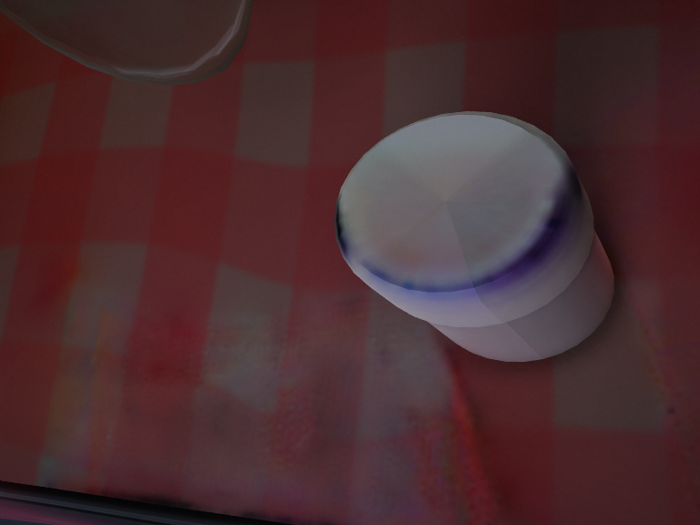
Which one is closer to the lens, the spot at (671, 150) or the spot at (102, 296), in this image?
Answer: the spot at (671, 150)
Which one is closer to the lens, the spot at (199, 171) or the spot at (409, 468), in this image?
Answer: the spot at (409, 468)
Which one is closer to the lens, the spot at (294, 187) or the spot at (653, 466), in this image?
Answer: the spot at (653, 466)
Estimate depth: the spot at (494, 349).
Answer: 9.0 inches
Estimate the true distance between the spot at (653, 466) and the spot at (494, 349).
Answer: 2.0 inches
